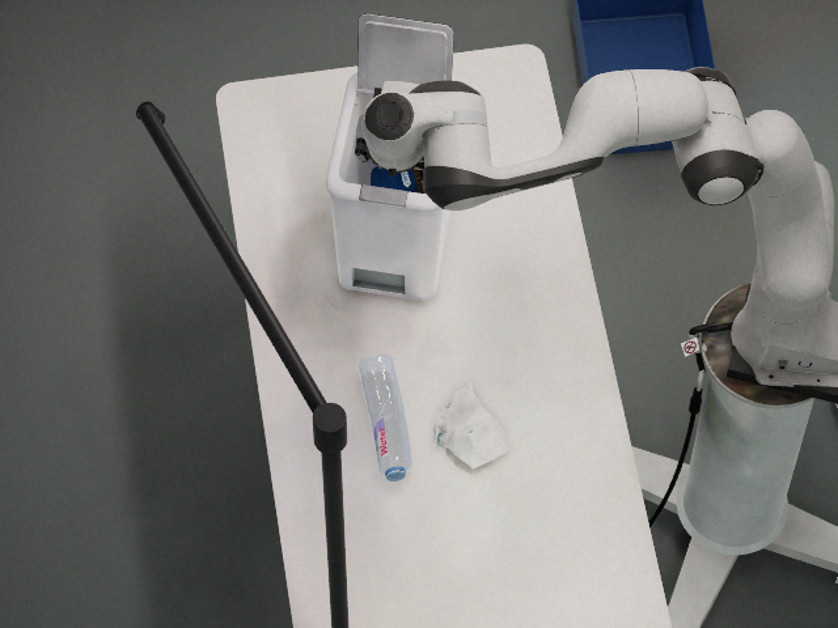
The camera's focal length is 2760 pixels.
Input: Could you tell me the width of the crumpled white wrapper at (465, 412), in m?
Output: 0.10 metres
Input: How wide is the clear plastic bottle at (385, 442) where the fingers would close on it, in m?
Output: 0.06 metres
Input: Guess how far the clear plastic bottle at (385, 442) is from the lens. Use m.
Output: 4.46 metres
